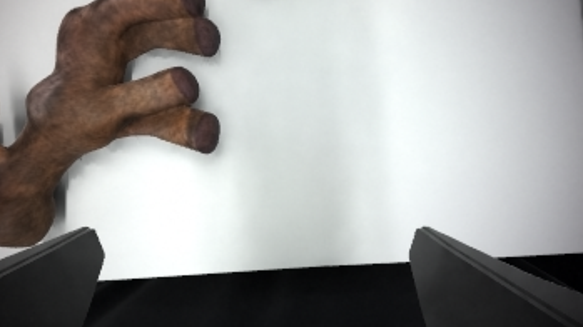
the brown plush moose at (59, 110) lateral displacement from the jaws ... 15cm left
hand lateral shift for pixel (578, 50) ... 23cm right
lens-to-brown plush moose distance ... 33cm
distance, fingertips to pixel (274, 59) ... 28cm
